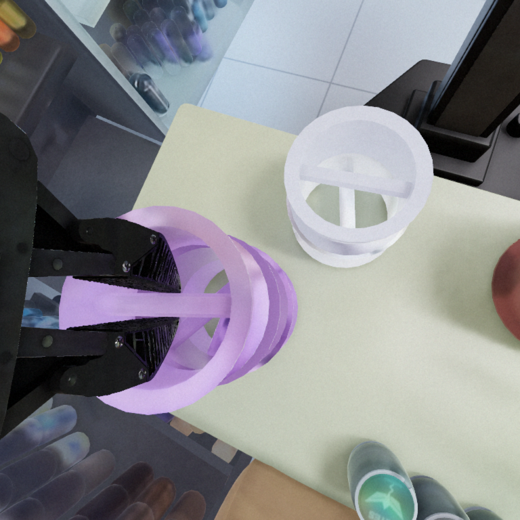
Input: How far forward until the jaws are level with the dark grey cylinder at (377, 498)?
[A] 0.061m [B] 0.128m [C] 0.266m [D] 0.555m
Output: B
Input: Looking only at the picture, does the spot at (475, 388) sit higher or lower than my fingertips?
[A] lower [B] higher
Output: A
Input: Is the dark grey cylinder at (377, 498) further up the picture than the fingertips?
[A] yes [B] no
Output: B
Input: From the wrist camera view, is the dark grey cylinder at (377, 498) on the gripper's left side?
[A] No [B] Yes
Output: A
